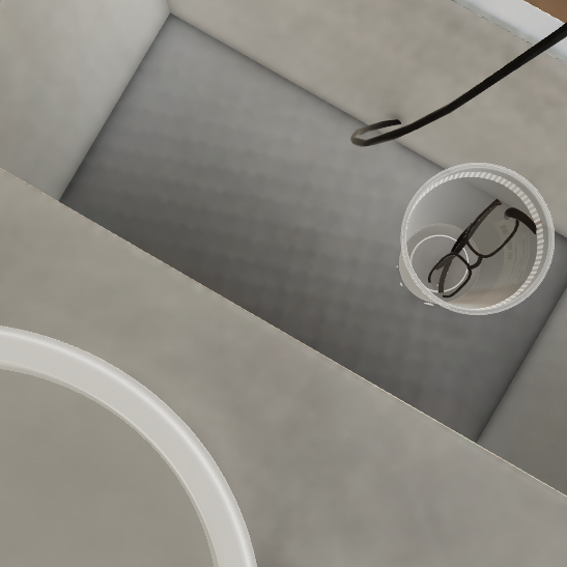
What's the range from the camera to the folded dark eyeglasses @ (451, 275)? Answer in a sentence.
The camera is 614 mm from the folded dark eyeglasses @ (451, 275).
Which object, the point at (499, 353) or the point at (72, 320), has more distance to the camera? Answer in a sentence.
The farther one is the point at (499, 353).
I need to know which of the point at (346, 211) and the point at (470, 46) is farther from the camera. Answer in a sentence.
That's the point at (346, 211).
